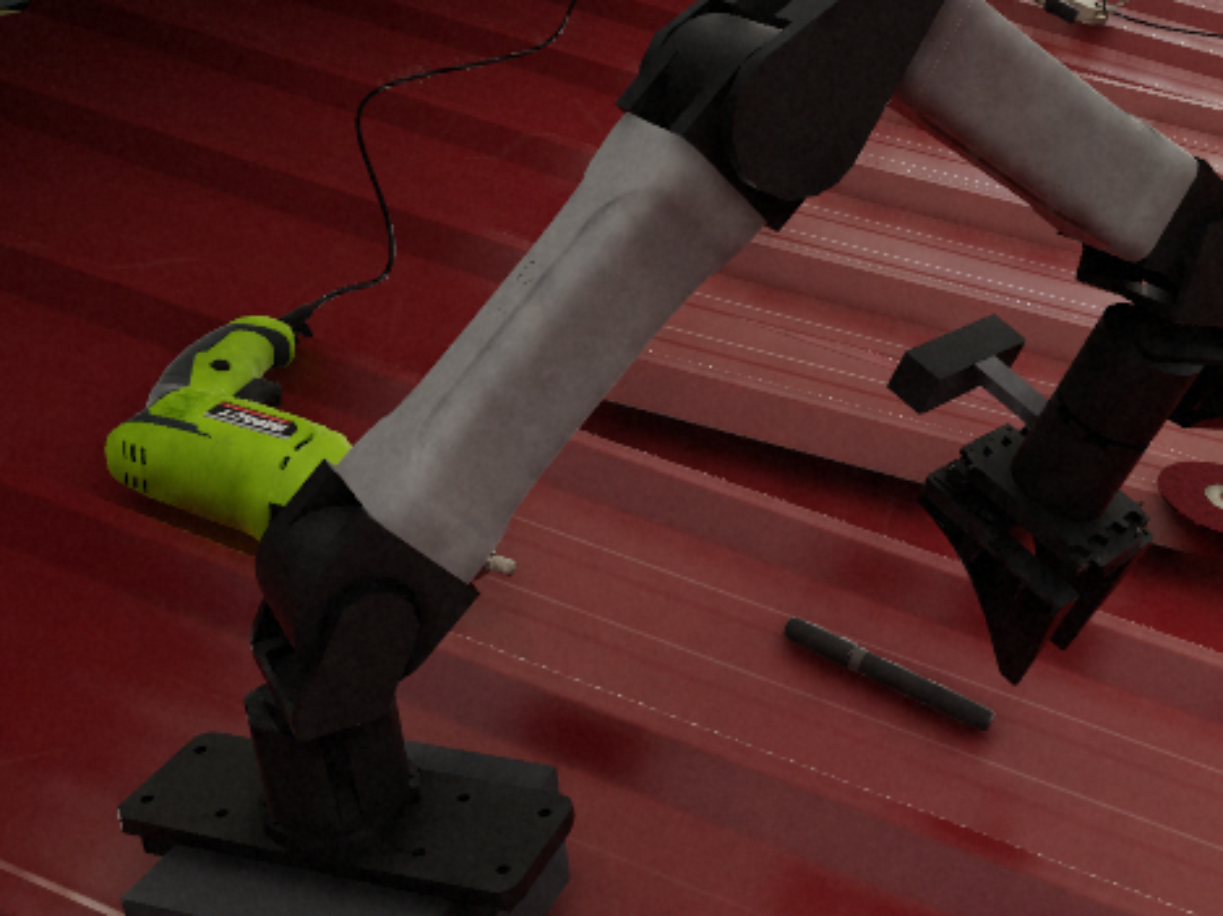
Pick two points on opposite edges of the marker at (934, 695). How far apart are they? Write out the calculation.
Physical size ≈ 9.4 cm
Edge pixels: (850, 655), (990, 722)
Size in pixels = √((990 - 850)² + (722 - 655)²) = 155 px
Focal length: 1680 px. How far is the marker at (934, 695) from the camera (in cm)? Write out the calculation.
Distance from the camera = focal length · physical size / size in pixels = 1680 · 9.4 / 155 = 101.9 cm
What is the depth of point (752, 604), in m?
1.079
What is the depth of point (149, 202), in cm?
142.3
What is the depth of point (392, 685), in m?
0.685
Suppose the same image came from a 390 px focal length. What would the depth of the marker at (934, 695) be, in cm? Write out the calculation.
Distance from the camera = focal length · physical size / size in pixels = 390 · 9.4 / 155 = 23.7 cm
